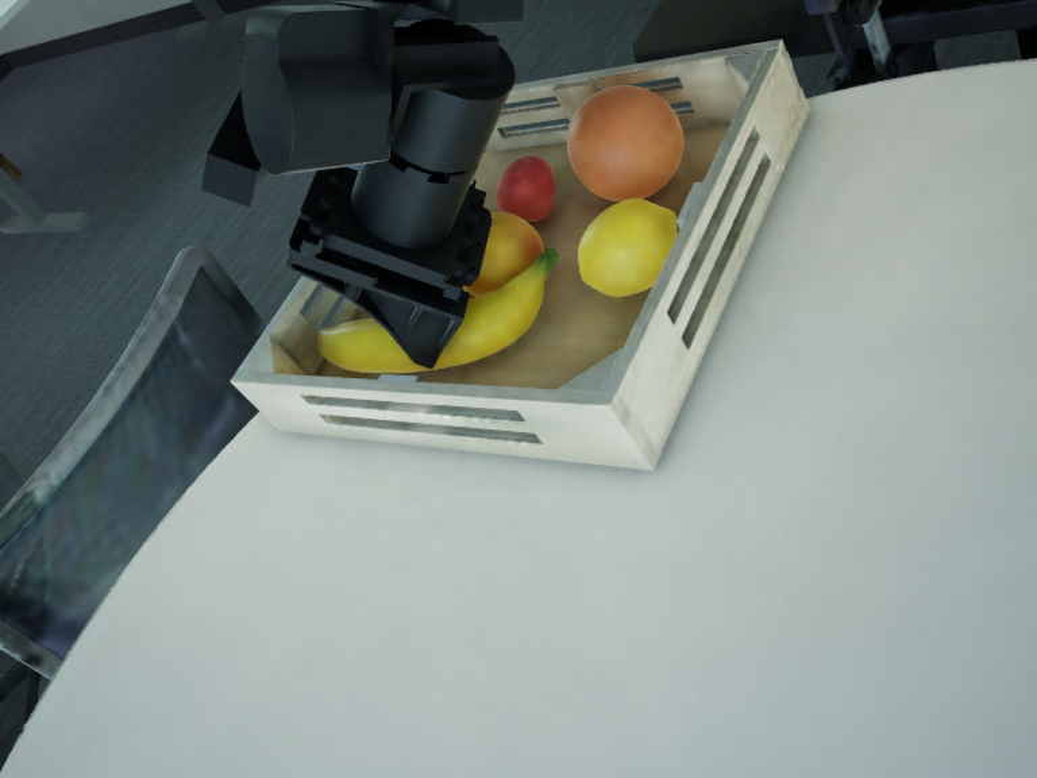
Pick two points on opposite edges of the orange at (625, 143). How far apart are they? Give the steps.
True size ≈ 7.2 cm
Edges: (567, 143), (682, 143)
Size in pixels = 682 − 567 = 115 px
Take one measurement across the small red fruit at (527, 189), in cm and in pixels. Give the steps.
True size ≈ 4.0 cm
Edges: (495, 189), (554, 189)
Size in pixels = 554 − 495 = 59 px
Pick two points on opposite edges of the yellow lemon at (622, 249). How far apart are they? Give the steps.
True size ≈ 5.8 cm
Edges: (602, 293), (646, 201)
Size in pixels = √((646 − 602)² + (293 − 201)²) = 102 px
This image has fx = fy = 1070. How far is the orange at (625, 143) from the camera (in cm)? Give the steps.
Distance = focal length × true size / size in pixels = 1070 × 7.2 / 115 = 67.0 cm
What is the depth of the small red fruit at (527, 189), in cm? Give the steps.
Distance = focal length × true size / size in pixels = 1070 × 4.0 / 59 = 72.5 cm
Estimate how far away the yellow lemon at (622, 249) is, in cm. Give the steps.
Distance = focal length × true size / size in pixels = 1070 × 5.8 / 102 = 60.8 cm
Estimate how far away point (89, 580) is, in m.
1.03
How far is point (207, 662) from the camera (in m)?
0.62
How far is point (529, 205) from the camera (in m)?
0.71
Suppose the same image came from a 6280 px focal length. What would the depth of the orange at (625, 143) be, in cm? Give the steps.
Distance = focal length × true size / size in pixels = 6280 × 7.2 / 115 = 393.2 cm
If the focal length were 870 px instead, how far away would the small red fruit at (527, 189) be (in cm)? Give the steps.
Distance = focal length × true size / size in pixels = 870 × 4.0 / 59 = 59.0 cm
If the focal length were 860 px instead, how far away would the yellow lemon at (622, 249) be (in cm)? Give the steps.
Distance = focal length × true size / size in pixels = 860 × 5.8 / 102 = 48.9 cm
